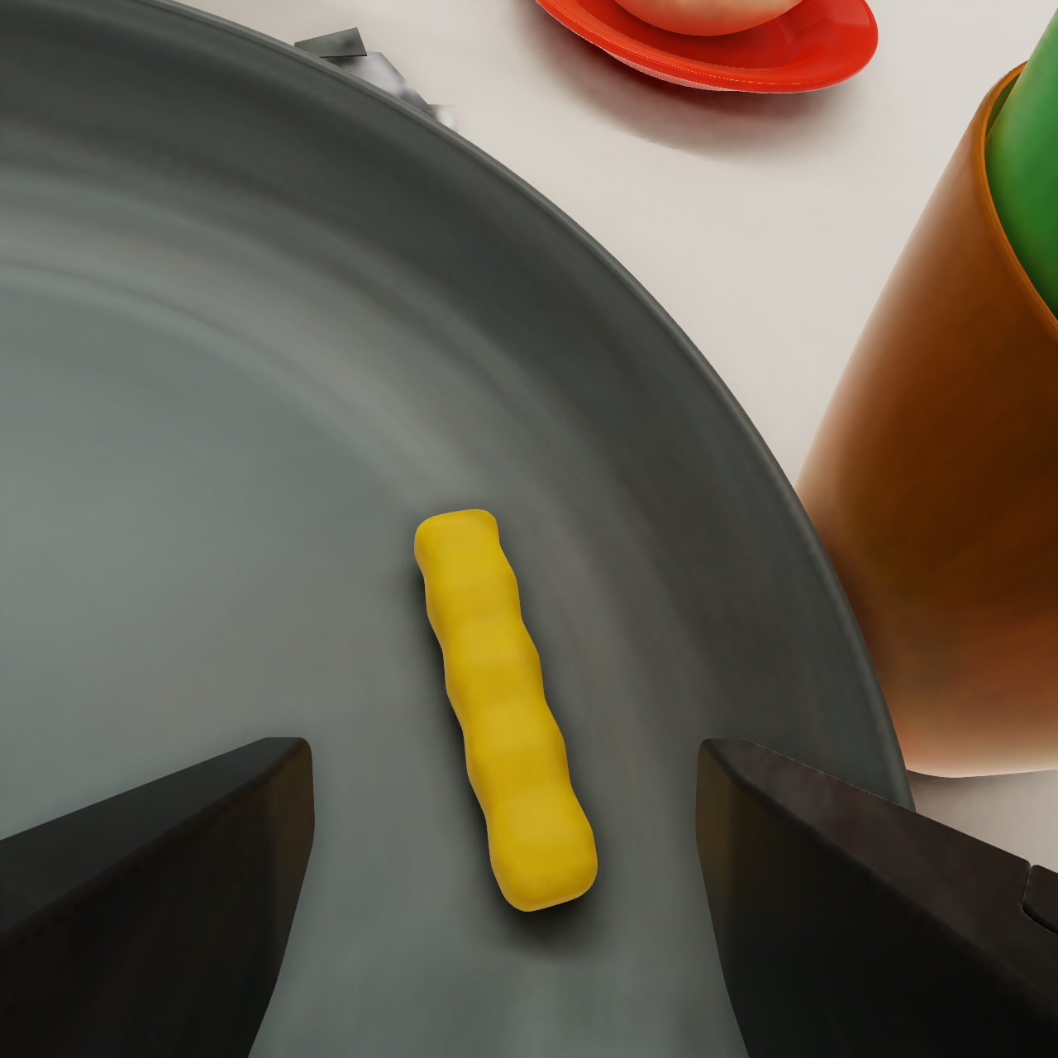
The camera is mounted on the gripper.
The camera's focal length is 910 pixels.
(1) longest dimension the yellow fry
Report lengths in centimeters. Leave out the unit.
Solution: 5.2
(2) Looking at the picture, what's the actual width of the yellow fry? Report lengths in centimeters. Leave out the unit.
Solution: 1.2
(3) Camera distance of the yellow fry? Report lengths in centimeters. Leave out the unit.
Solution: 10.4
